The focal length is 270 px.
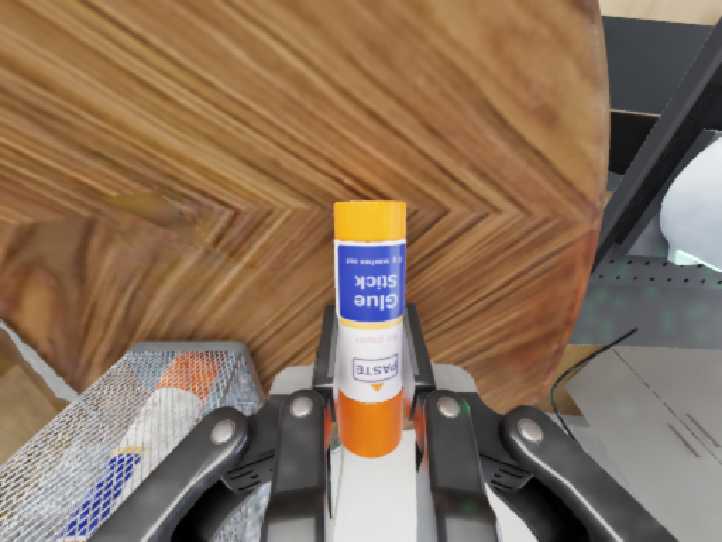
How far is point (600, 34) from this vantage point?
86 mm

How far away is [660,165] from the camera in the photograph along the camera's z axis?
302 mm

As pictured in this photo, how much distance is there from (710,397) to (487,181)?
1971 mm

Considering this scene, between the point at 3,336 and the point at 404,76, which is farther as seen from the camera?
the point at 3,336

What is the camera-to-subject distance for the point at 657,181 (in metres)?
0.304

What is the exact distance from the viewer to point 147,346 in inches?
6.23

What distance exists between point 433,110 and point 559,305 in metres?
0.127

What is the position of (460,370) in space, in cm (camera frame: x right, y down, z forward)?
(3.1, 3.1, 8.6)

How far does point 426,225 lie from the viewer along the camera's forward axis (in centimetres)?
12.4

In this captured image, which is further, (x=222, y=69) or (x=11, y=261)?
(x=11, y=261)

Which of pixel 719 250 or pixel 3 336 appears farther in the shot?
pixel 719 250

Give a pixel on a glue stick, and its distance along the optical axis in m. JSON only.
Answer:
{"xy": [358, 240], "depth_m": 0.089}

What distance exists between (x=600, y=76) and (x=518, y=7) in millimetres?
38

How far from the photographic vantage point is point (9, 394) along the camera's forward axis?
0.511 ft

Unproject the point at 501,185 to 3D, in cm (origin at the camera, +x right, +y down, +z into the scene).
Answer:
(5.8, -3.6, 11.4)

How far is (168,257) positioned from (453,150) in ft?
0.452

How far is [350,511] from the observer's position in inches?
58.22

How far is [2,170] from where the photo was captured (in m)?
0.108
